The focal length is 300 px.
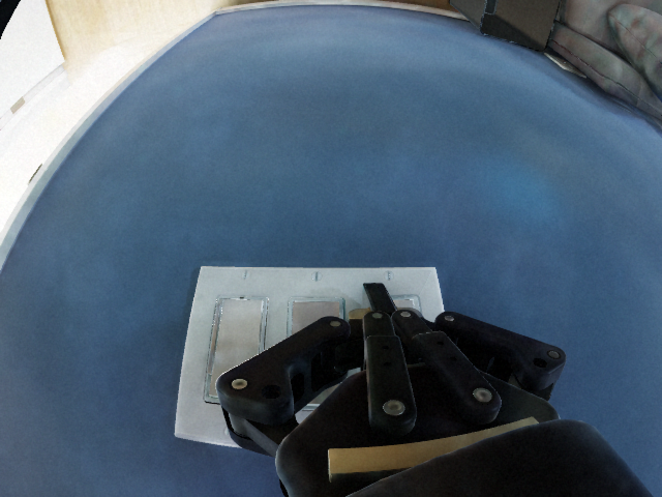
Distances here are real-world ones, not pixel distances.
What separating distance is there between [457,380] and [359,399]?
2.9 centimetres

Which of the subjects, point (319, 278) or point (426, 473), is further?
point (319, 278)

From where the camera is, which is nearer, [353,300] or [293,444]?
[293,444]

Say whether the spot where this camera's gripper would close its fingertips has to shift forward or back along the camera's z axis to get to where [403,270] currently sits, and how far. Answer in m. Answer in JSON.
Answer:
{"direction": "forward", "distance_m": 0.021}

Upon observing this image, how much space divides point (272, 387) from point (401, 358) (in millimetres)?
40

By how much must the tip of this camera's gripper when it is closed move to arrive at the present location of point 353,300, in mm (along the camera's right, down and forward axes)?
(-10, 2, 9)

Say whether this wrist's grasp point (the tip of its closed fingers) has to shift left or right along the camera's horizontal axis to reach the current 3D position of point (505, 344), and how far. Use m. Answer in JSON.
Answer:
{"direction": "right", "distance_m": 0.043}

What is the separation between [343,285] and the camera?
0.183 meters

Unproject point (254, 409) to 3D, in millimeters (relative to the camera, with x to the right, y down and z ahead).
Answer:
(-21, 45, 72)

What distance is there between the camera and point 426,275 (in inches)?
7.37

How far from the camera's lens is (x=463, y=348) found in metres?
0.118

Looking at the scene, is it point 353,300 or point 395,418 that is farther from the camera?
point 353,300

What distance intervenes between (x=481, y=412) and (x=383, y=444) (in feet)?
0.087

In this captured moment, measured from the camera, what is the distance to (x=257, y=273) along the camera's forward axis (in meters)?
0.186

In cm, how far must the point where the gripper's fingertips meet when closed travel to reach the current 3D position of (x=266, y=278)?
6.7

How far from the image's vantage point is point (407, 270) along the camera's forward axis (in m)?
0.189

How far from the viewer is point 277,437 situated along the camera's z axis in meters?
0.069

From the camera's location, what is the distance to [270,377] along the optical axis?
0.270ft

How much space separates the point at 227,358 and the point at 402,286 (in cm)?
11.5

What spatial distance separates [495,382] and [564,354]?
0.035 metres

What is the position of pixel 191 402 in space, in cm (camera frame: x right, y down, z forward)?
(-7.8, 8.6, 13.8)

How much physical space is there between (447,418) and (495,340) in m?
0.047

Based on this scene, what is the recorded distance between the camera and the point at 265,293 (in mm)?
178

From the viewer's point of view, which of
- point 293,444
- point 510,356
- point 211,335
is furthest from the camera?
point 211,335

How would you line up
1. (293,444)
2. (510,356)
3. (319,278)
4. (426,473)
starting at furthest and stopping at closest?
1. (319,278)
2. (510,356)
3. (293,444)
4. (426,473)

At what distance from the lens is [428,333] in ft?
0.323

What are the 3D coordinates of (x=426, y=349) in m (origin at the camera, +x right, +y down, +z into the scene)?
(0.032, 0.033, 0.090)
